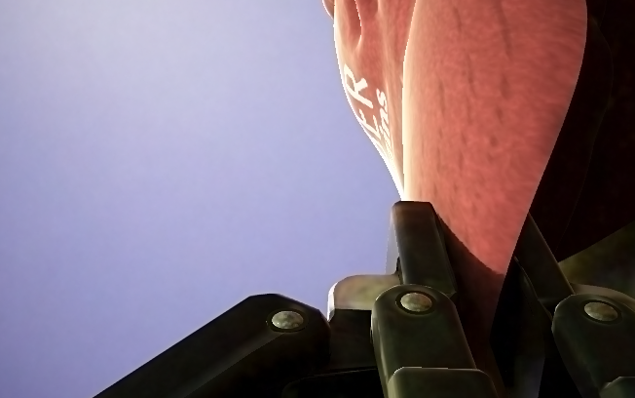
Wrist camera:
If you measured from the camera, would the spot at pixel column 455, row 99 or the spot at pixel column 314, row 301 be closer? Answer: The spot at pixel column 455, row 99
how far between the spot at pixel column 56, row 361 and the spot at pixel column 164, row 53
Report lengths in inches. Answer: 12.0 inches
Tell me the distance between the spot at pixel column 455, row 99 and the spot at pixel column 269, row 161. Report lengths in inches. Answer: 20.0 inches
Is the spot at pixel column 164, row 53 set back farther from the camera than the spot at pixel column 56, row 361? (Y/N) Answer: N
Which is further into the scene, the spot at pixel column 466, row 278 or the spot at pixel column 578, row 117? Answer: The spot at pixel column 578, row 117
What's the distance from my viewpoint to the spot at pixel column 269, row 161? Report lengths in inches. Answer: 26.4 inches
Estimate how far the spot at pixel column 314, row 301 lies from the spot at pixel column 466, row 278 in the physical scene. Report lengths in inches. Answer: 21.0 inches
